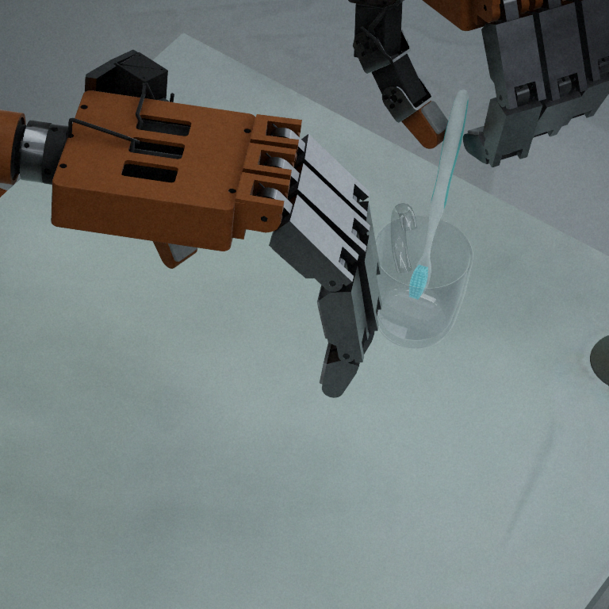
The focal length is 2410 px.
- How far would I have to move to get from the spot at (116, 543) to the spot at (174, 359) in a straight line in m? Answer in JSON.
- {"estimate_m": 0.18}
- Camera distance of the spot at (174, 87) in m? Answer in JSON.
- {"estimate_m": 2.13}
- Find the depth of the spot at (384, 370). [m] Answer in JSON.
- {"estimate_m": 1.93}
